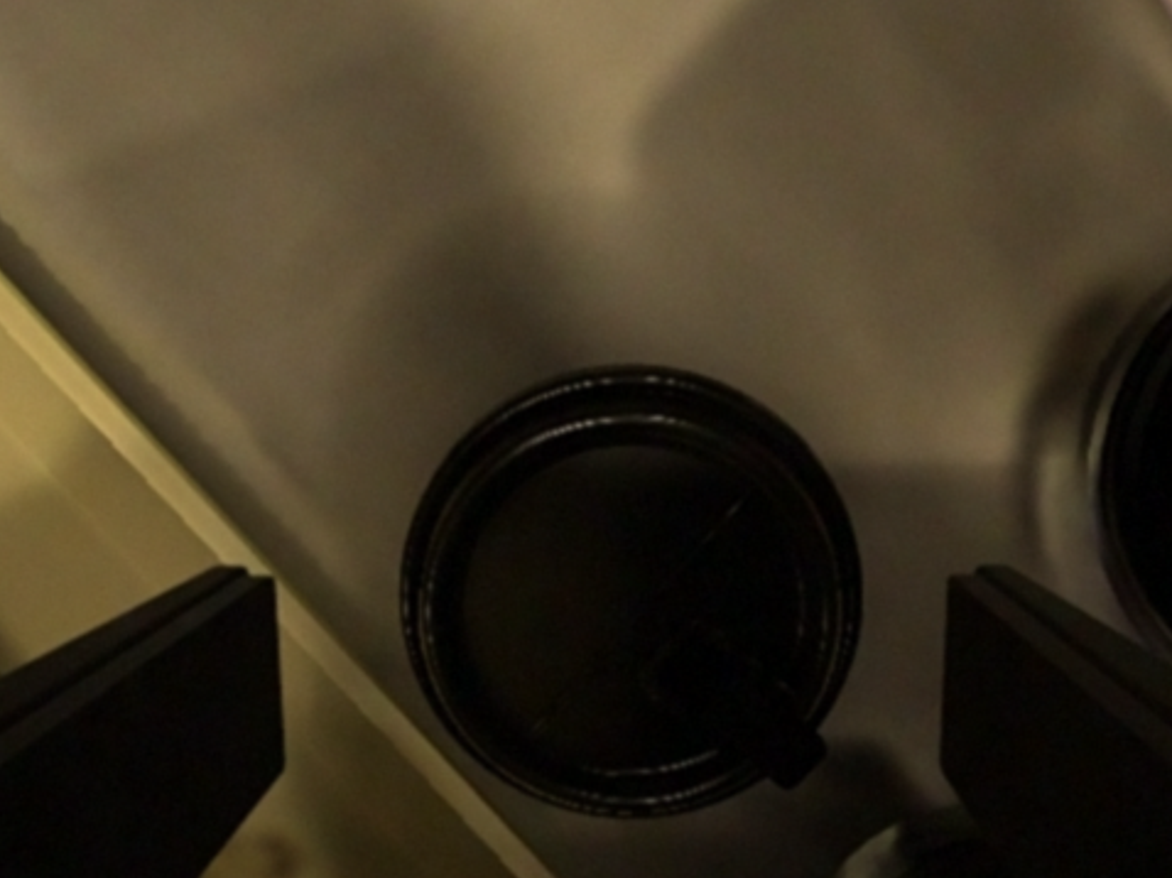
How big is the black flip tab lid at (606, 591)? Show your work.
True size ≈ 8.9 cm
Opposite edges: (397, 591), (865, 591)
Apparent size = 865 - 397 = 468 px
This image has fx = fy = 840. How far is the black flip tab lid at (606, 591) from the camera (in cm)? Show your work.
Distance from the camera = focal length × true size / apparent size = 840 × 8.9 / 468 = 16.0 cm
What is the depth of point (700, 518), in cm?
15.4
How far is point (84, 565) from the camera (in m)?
0.15
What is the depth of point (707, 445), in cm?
14.9
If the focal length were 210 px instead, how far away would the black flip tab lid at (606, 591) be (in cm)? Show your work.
Distance from the camera = focal length × true size / apparent size = 210 × 8.9 / 468 = 4.0 cm
